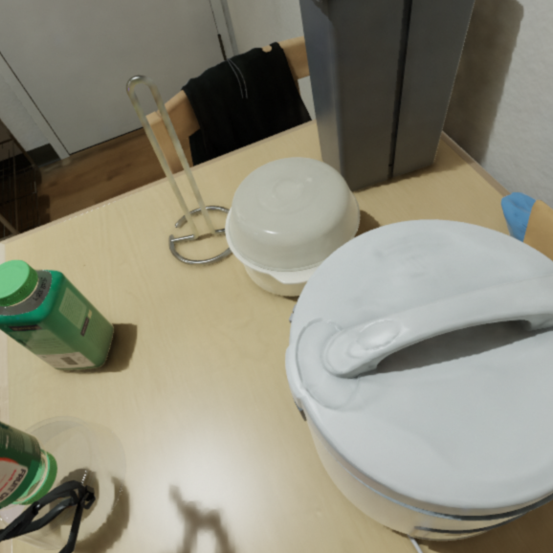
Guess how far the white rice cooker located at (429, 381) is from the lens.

35.2 centimetres

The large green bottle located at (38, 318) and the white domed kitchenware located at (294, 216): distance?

34.7 centimetres

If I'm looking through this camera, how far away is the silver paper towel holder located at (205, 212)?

73.4 centimetres

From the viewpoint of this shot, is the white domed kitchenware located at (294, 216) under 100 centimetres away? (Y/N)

Y

